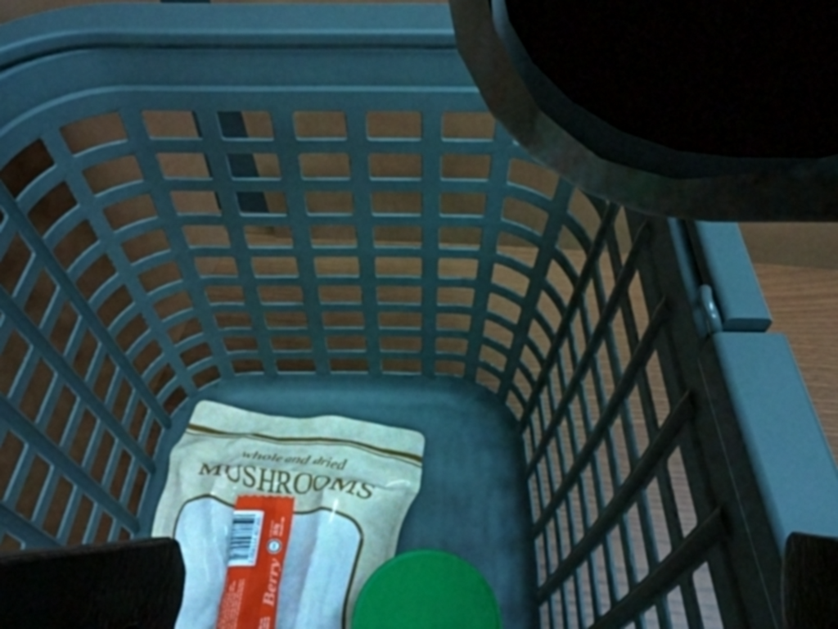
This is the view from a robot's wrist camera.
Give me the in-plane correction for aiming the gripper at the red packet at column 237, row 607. Left by 9.9 cm / down by 12.7 cm.
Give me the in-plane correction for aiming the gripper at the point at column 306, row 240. Left by 6.9 cm / up by 5.7 cm.
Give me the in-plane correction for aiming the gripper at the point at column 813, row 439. Right by 8.8 cm / up by 0.5 cm.
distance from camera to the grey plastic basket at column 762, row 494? 15.7 cm.
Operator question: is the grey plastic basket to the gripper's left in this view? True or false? False.
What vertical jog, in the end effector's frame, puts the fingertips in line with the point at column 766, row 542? Down by 1.6 cm.
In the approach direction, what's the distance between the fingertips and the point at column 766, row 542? 5.3 cm.
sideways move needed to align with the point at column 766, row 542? Right by 7.2 cm.
